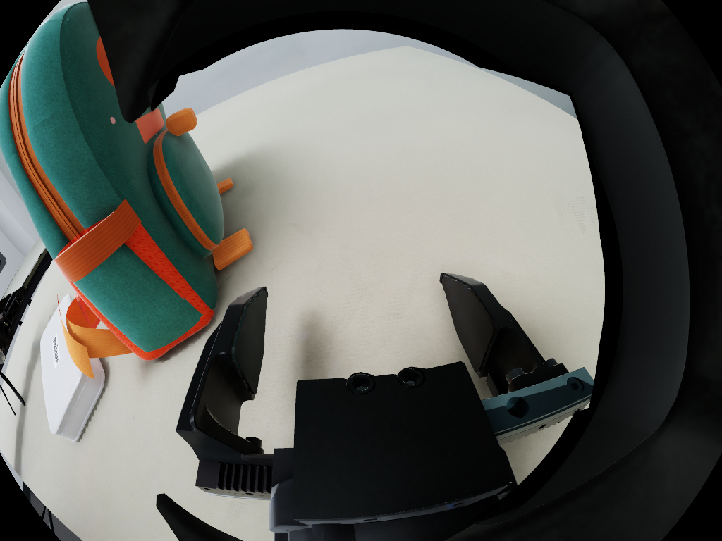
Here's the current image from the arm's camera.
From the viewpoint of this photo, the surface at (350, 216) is 203 millimeters away.
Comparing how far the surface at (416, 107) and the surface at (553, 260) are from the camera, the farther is the surface at (416, 107).
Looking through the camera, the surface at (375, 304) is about 152 millimeters away.
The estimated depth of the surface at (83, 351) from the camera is 107 millimeters.
